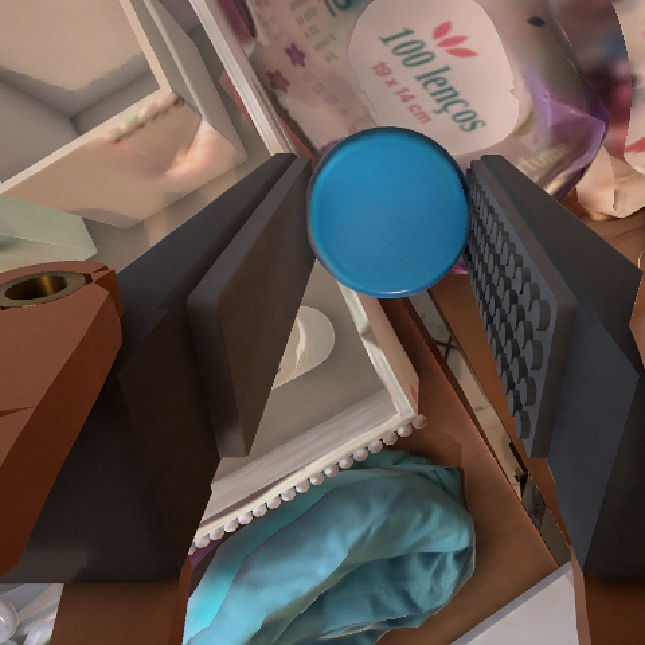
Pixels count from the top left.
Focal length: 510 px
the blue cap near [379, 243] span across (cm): 3.1
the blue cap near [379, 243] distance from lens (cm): 9.7
